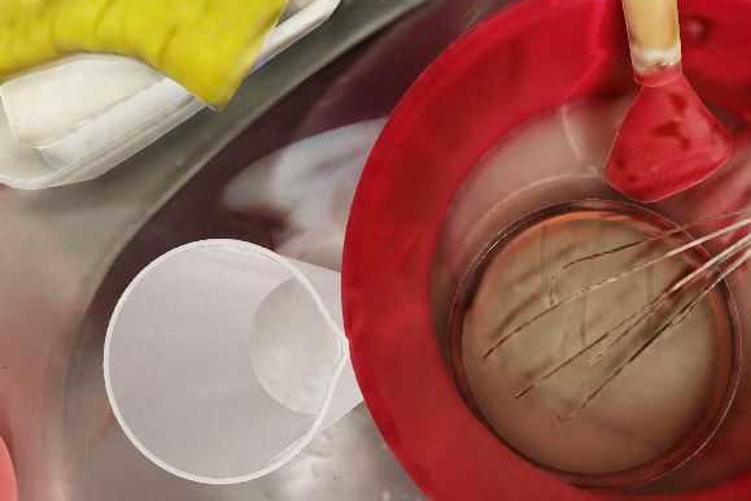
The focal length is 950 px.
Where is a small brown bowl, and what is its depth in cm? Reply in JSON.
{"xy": [525, 222], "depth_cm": 41.4}
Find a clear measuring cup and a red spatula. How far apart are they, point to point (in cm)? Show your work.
Clear measuring cup: pixel (192, 397), depth ≈ 38.8 cm
Red spatula: pixel (649, 146), depth ≈ 38.0 cm
Gap across the image ≈ 21.0 cm
Depth gap = 38.8 - 38.0 = 0.8 cm
Total distance = √(gap across the image² + depth gap²) = √(21.0² + 0.8²) = 21.0 cm
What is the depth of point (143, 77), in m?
0.357
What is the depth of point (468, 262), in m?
0.428
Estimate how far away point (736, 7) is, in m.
0.341
